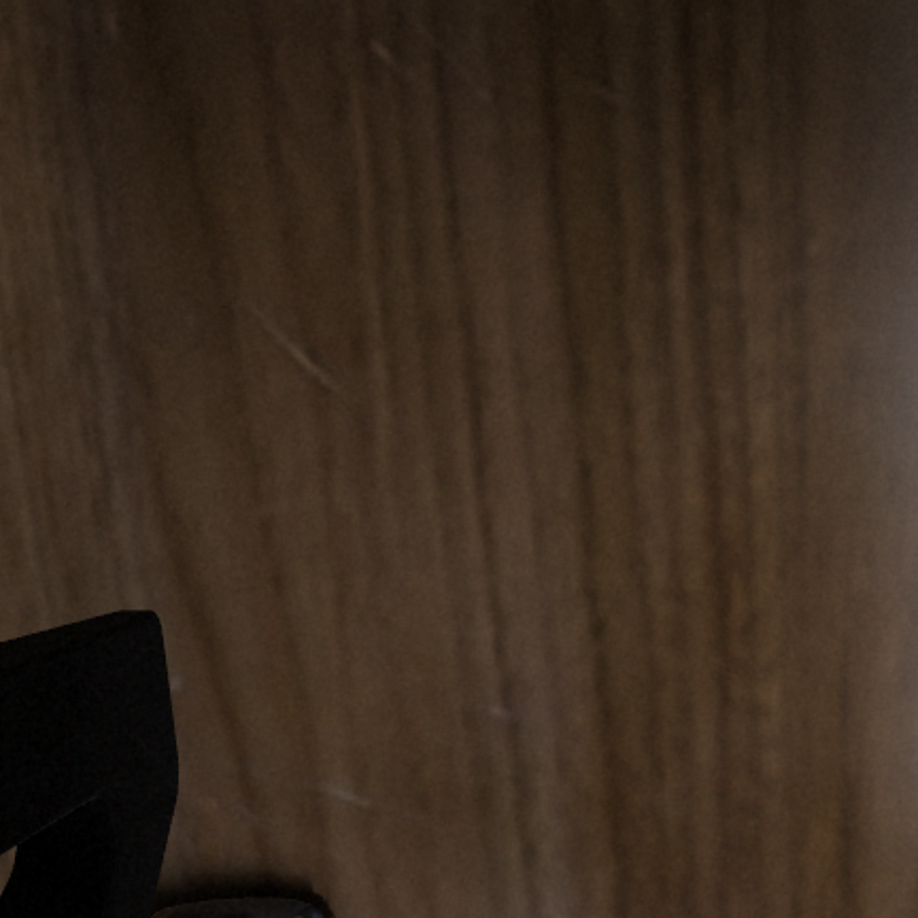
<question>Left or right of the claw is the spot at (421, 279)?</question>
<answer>left</answer>
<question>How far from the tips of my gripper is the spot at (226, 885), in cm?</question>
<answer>17.0 cm</answer>
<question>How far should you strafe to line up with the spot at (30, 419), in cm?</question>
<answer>left 9.7 cm</answer>
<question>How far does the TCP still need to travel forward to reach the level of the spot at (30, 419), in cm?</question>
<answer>11.9 cm</answer>
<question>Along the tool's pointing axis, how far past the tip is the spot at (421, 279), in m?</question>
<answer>0.113 m</answer>
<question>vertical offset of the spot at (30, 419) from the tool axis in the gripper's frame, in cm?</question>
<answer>down 2.7 cm</answer>
